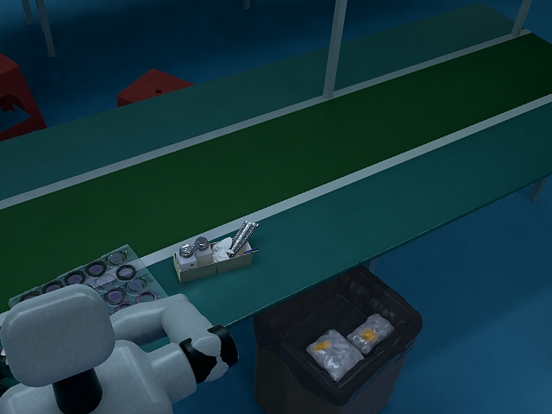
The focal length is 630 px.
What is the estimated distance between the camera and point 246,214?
2055mm

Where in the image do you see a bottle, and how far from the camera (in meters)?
(188, 263), 1.801 meters

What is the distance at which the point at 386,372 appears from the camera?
6.802 feet

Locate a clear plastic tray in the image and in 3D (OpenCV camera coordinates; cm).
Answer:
(131,289), at (-41.6, 23.7, 181.1)

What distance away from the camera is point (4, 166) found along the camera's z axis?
2143 mm

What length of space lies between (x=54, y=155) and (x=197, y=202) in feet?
1.81

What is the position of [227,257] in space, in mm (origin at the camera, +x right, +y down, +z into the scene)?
(-144, 149, 1854)

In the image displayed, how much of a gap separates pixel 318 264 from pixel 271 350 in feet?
1.09

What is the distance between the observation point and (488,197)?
86.08 inches

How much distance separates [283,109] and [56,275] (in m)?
1.09

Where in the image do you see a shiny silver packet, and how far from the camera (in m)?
(246,234), 1.900 m

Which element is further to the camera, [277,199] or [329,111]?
[329,111]

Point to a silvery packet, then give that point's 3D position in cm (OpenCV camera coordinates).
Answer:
(324, 348), at (15.5, 44.9, 200.1)

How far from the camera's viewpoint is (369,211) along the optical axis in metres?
2.10

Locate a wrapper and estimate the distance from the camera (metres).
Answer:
[370,330], 2.076 metres

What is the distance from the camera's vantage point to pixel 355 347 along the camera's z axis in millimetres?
2051

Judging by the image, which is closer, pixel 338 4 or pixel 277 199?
pixel 277 199

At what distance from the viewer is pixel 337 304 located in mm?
2193

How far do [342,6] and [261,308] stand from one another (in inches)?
44.92

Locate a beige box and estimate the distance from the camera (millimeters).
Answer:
(244, 259), 1872 millimeters

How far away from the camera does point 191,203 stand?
2.08m

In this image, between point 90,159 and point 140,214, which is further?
point 90,159

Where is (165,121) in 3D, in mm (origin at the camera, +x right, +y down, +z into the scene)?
(-418, -324, 2373)
